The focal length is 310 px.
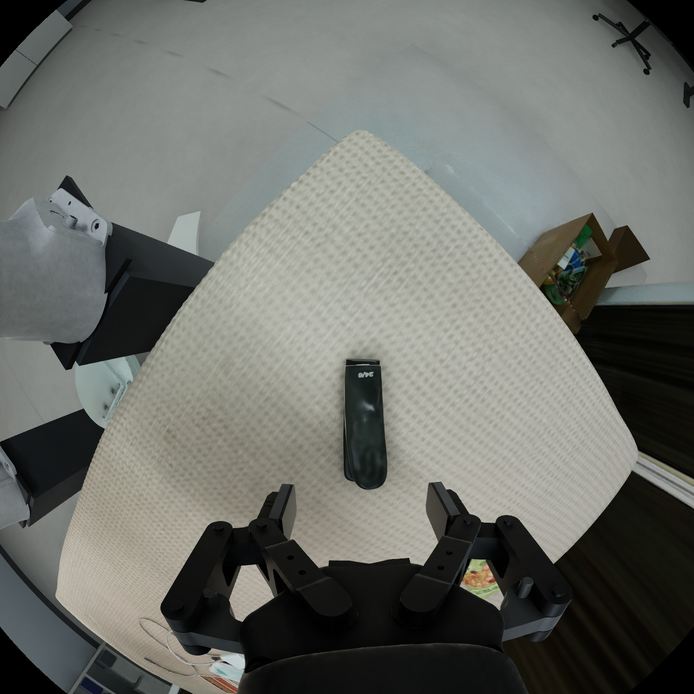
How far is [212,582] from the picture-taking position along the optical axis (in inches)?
3.17

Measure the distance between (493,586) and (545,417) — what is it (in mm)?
246

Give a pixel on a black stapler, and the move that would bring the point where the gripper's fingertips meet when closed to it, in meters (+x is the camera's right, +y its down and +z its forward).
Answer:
[359, 373], offset (0.001, -0.065, 0.088)

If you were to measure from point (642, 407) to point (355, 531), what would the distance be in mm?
730

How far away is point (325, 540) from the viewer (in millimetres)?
298

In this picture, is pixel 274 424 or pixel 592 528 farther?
pixel 592 528

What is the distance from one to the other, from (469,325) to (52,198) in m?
0.552

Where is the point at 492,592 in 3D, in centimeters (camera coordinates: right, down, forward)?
(20.6, 34.7, 30.2)

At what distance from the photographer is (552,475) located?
29.4 centimetres

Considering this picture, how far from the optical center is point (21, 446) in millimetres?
346

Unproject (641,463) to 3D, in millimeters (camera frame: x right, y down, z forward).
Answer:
(663, 262, 427)

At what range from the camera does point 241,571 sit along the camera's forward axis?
0.304 metres

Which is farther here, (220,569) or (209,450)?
(209,450)

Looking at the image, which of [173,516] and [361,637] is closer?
[361,637]

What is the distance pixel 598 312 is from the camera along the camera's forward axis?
29.43 inches

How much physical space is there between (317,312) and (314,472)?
15.8 cm

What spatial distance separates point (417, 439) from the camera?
0.939 feet

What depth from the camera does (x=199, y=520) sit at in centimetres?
29.6
